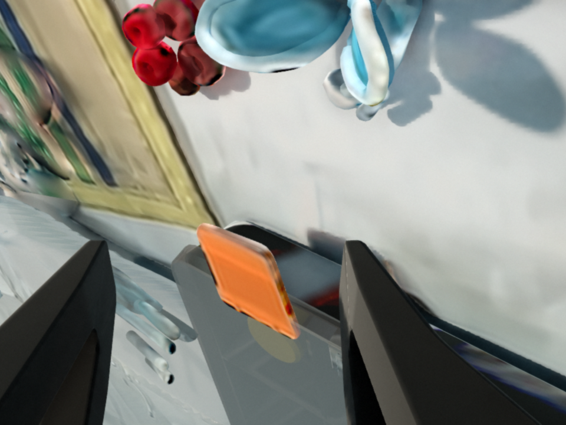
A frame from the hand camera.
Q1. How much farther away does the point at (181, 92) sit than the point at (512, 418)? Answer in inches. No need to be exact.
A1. About 9 inches

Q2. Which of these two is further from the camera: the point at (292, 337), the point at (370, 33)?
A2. The point at (292, 337)

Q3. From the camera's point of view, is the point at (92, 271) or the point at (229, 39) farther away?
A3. The point at (229, 39)

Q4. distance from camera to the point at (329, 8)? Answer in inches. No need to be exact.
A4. About 8 inches

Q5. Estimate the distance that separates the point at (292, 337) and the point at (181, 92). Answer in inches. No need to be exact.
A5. About 4 inches

